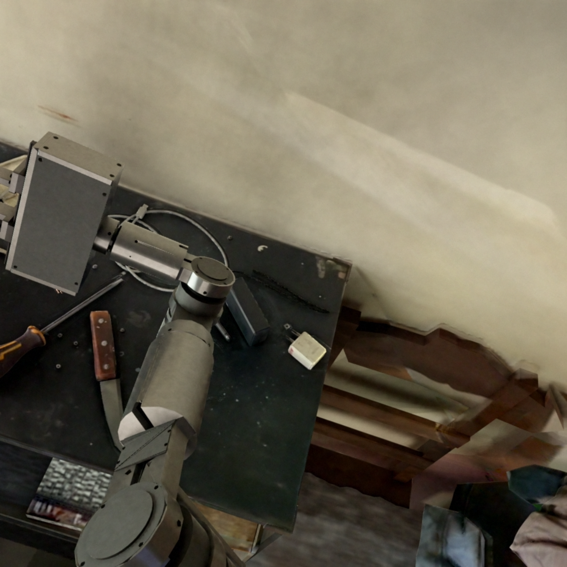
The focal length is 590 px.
Input: between the thin dark cord at (325,310) and the surface at (96,197) which is further from camera
Tell me briefly.
Output: Looks like the thin dark cord at (325,310).
Input: Depth-wise, which is further back, the surface at (174,365) or the reddish-brown wooden chair at (387,349)? Tell me briefly.
Output: Looks like the reddish-brown wooden chair at (387,349).
Input: What's the camera depth reading for the brown handled knife at (105,370)? Tell me briefly.
Output: About 77.2 centimeters from the camera.
Input: Tell me the distance from the viewpoint to the white wall charger at (307,349). Tell me briefly.
Output: 84.9 centimeters.
Input: In this picture, how far from the camera is the surface at (44,186)? Tell me briefly.
Output: About 60.0 centimeters from the camera.
Input: Please compute the straight-line distance between the brown handled knife at (105,370) and the surface at (419,384). Tell me briefly.
Output: Approximately 65.2 centimeters.
Input: For my depth test, please say which of the surface at (316,488) and the white cable at (144,208) is the farther object. Tell me briefly.
Output: The surface at (316,488), I'd say.
